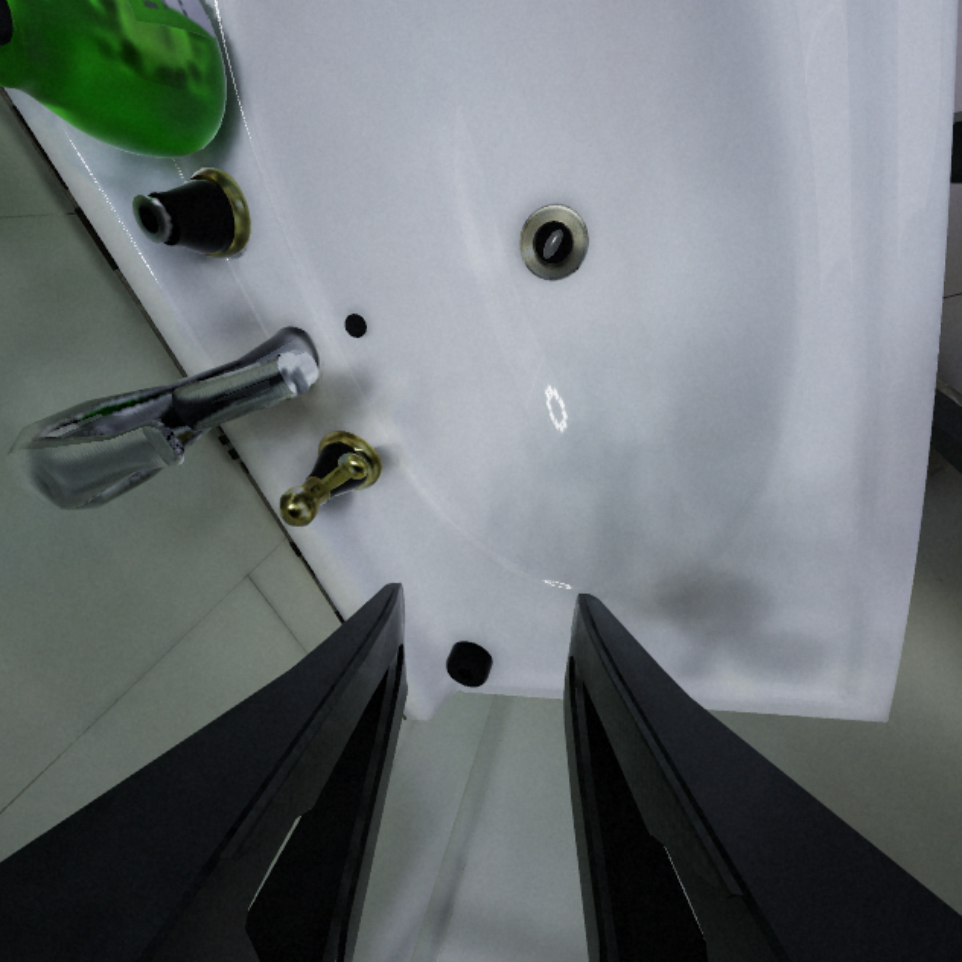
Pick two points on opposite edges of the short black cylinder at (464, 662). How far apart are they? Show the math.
True span ≈ 4.9 cm
Edge pixels: (449, 655), (489, 673)
Span in the image = √((489 − 449)² + (673 − 655)²) = 44 px
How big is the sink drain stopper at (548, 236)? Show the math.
True span ≈ 6.5 cm
Edge pixels: (528, 216), (579, 267)
Span in the image = √((579 − 528)² + (267 − 216)²) = 72 px
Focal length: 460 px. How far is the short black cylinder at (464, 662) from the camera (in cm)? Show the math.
Distance from the camera = focal length × true span / span in the image = 460 × 4.9 / 44 = 51.2 cm
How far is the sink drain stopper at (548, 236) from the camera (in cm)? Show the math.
Distance from the camera = focal length × true span / span in the image = 460 × 6.5 / 72 = 41.5 cm
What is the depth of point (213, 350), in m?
0.372
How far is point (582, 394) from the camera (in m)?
0.468
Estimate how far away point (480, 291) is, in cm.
44.9
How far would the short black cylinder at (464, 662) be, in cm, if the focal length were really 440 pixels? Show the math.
Distance from the camera = focal length × true span / span in the image = 440 × 4.9 / 44 = 49.0 cm
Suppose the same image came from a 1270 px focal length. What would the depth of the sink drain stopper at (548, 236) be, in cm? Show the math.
Distance from the camera = focal length × true span / span in the image = 1270 × 6.5 / 72 = 114.7 cm
